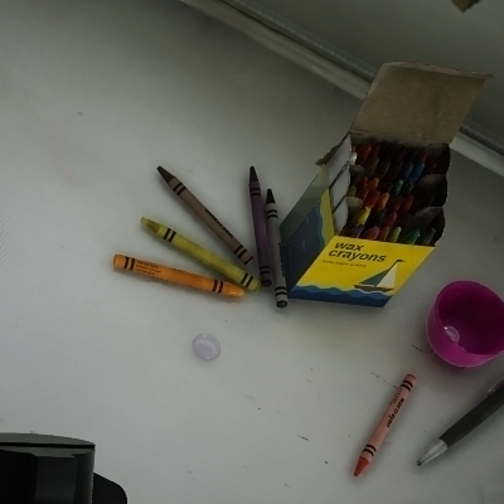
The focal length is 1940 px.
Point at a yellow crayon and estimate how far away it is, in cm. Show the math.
Pixel: (168, 232)
Endpoints: (141, 218), (258, 287)
Apparent size = √((258 − 141)² + (287 − 218)²) = 136 px
Physical size ≈ 9.2 cm
Depth = focal length × physical size ÷ apparent size = 1940 × 9.2 ÷ 136 = 131.2 cm
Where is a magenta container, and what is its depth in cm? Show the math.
Pixel: (479, 340)
Endpoints: (451, 363), (488, 288)
Apparent size = √((488 − 451)² + (363 − 288)²) = 84 px
Physical size ≈ 6.0 cm
Depth = focal length × physical size ÷ apparent size = 1940 × 6.0 ÷ 84 = 138.6 cm
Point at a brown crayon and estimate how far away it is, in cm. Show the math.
Pixel: (242, 256)
Endpoints: (157, 166), (250, 262)
Apparent size = √((250 − 157)² + (262 − 166)²) = 134 px
Physical size ≈ 9.3 cm
Depth = focal length × physical size ÷ apparent size = 1940 × 9.3 ÷ 134 = 134.6 cm
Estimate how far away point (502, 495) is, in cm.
130.3
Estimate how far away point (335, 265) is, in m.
1.29
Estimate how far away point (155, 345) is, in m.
1.27
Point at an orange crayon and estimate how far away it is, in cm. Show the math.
Pixel: (198, 282)
Endpoints: (113, 259), (244, 293)
Apparent size = √((244 − 113)² + (293 − 259)²) = 135 px
Physical size ≈ 9.3 cm
Depth = focal length × physical size ÷ apparent size = 1940 × 9.3 ÷ 135 = 133.6 cm
